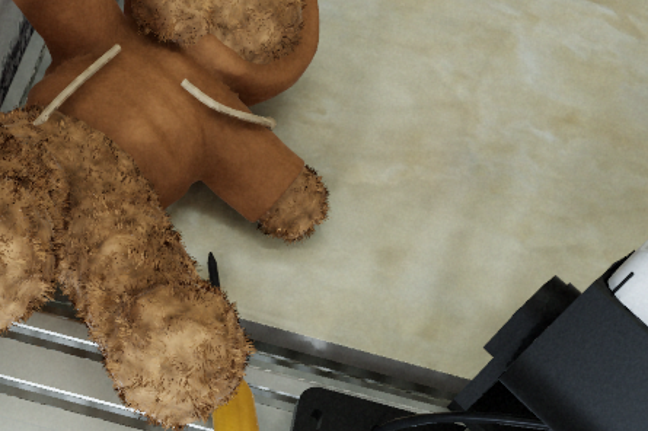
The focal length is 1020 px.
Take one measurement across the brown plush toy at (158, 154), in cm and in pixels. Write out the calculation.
Physical size ~ 17.4 cm
Edges: (11, 110), (331, 207)
Apparent size = sqrt((331 - 11)**2 + (207 - 110)**2) = 334 px
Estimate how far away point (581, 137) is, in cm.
62.1
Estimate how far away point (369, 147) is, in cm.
59.7
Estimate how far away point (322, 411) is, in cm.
49.7
